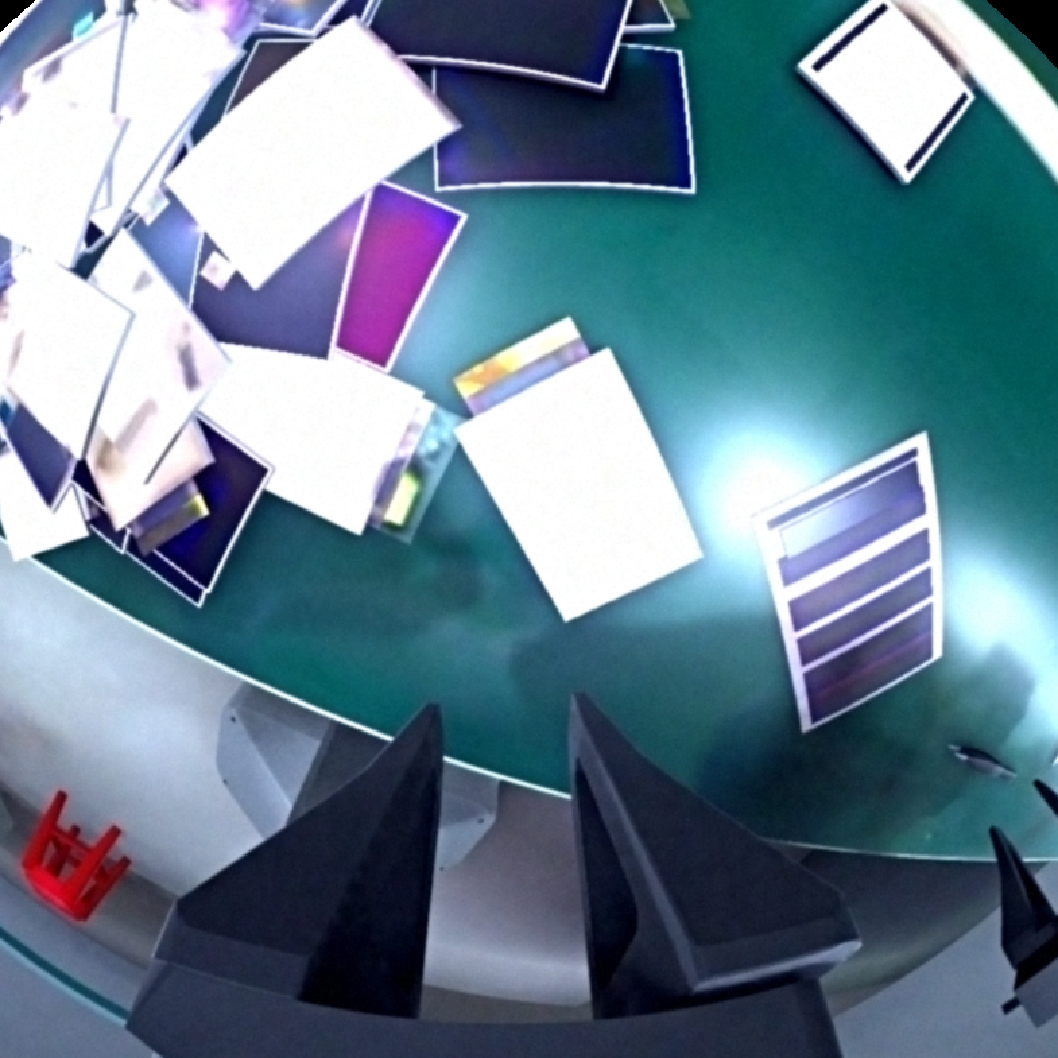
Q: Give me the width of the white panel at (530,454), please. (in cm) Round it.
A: That'd be about 4cm.
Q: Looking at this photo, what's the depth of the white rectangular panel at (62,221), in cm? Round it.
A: It's 8cm away.
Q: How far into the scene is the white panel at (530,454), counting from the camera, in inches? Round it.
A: That's 5in.
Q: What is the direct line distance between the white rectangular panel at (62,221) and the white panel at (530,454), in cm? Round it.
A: Around 15cm, point to point.
